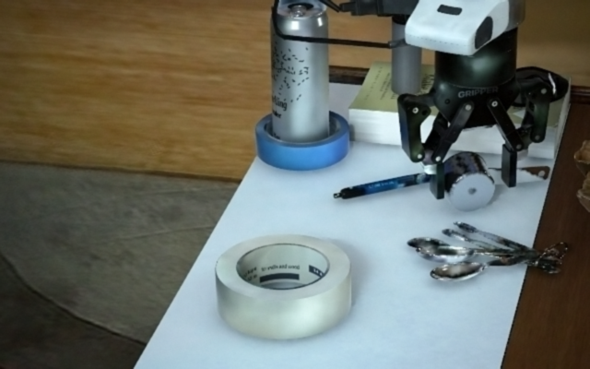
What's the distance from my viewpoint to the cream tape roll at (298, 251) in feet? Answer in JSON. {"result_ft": 5.5}
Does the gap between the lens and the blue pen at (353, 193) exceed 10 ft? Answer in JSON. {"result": false}
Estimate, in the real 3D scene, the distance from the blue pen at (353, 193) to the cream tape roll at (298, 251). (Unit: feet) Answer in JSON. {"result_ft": 0.6}
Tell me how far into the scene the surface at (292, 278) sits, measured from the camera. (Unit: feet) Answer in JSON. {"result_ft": 5.5}
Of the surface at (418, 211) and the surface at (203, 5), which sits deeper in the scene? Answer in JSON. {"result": "surface at (203, 5)"}
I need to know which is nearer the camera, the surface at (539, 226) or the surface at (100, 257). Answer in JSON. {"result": "surface at (539, 226)"}
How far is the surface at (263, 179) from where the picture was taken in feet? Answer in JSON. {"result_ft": 6.1}
